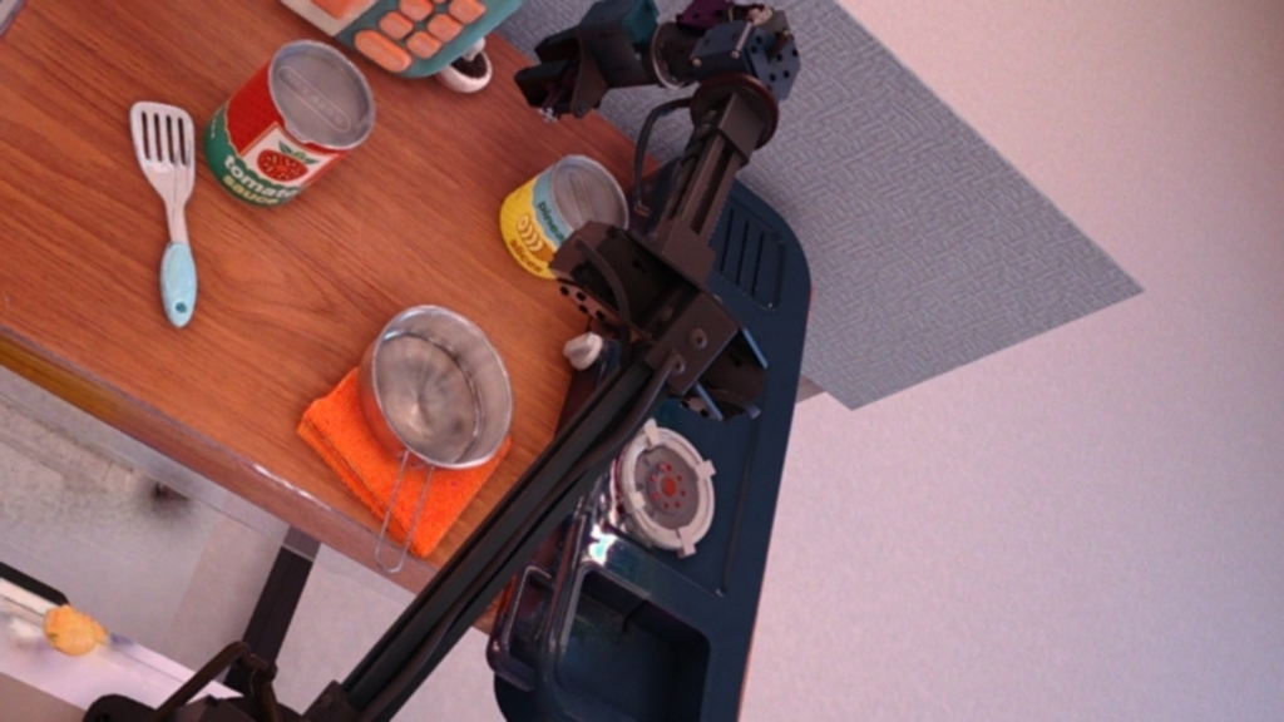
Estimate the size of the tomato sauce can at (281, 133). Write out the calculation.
True size ≈ 10.2 cm
Opposite edges: (226, 189), (353, 62)
Size in the image = √((353 - 226)² + (189 - 62)²) = 180 px
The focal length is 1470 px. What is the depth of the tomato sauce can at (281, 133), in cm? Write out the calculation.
Depth = focal length · true size / size in the image = 1470 · 10.2 / 180 = 83.3 cm
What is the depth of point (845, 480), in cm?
230.1
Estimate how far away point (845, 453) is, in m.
2.32
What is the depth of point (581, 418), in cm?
62.0
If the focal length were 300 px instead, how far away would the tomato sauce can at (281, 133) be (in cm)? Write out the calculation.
Depth = focal length · true size / size in the image = 300 · 10.2 / 180 = 17.0 cm
